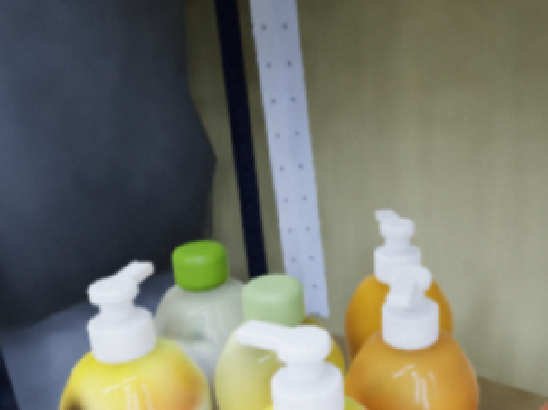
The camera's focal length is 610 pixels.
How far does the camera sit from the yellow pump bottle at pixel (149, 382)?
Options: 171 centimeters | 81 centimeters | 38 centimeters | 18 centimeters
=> 38 centimeters
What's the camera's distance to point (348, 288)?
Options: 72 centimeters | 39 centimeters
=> 72 centimeters
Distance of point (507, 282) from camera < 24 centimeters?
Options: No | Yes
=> No
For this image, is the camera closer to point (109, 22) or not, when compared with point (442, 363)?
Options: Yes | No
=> No
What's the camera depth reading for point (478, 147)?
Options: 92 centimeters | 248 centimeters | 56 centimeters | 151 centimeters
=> 56 centimeters
